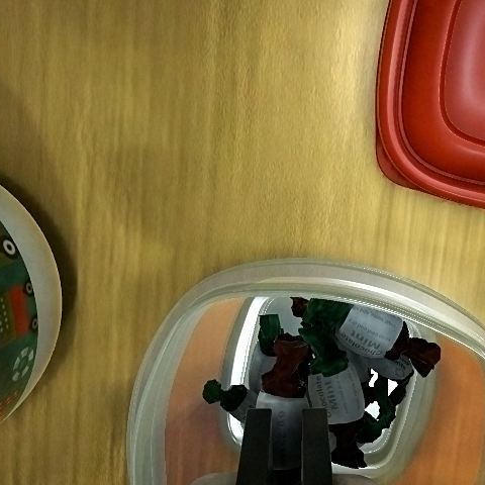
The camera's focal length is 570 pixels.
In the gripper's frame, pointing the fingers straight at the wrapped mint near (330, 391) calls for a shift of 15 millimeters to the right and 10 millimeters down.
